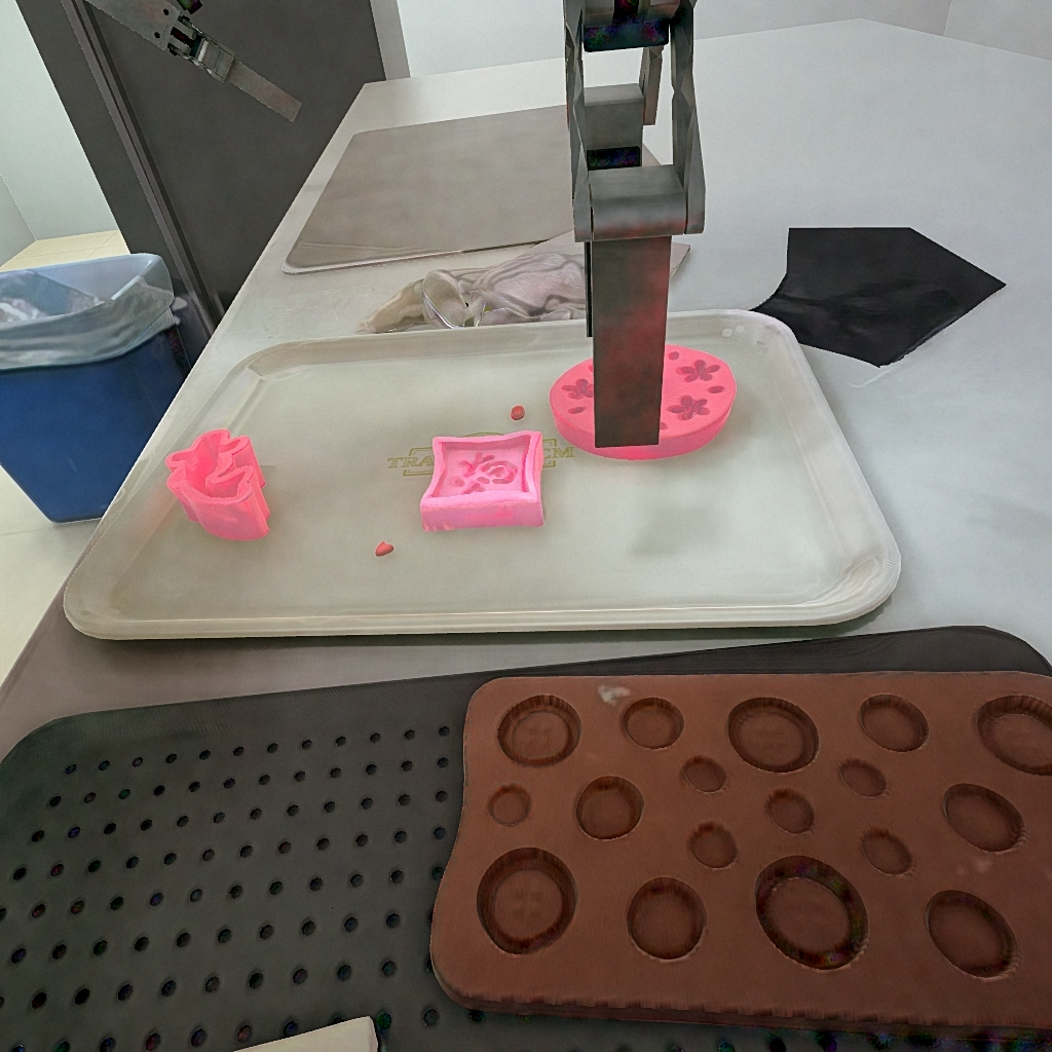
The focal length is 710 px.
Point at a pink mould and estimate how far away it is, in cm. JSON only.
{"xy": [223, 497], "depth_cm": 36.0}
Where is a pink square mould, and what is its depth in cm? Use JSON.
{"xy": [486, 477], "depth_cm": 36.4}
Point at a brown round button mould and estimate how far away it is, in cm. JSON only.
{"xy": [611, 901], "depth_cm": 20.7}
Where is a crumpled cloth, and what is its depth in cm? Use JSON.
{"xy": [522, 290], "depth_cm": 50.1}
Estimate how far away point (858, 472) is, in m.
0.334
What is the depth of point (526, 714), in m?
0.265
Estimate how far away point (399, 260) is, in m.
0.659
